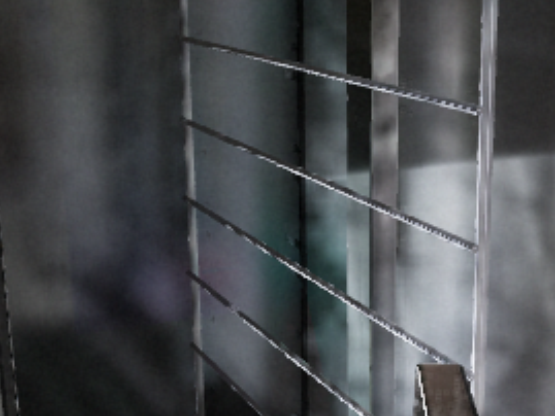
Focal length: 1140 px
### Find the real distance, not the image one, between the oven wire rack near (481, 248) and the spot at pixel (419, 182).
115 mm

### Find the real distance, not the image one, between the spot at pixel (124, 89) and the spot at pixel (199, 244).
62 mm

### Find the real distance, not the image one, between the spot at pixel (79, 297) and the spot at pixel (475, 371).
204 mm

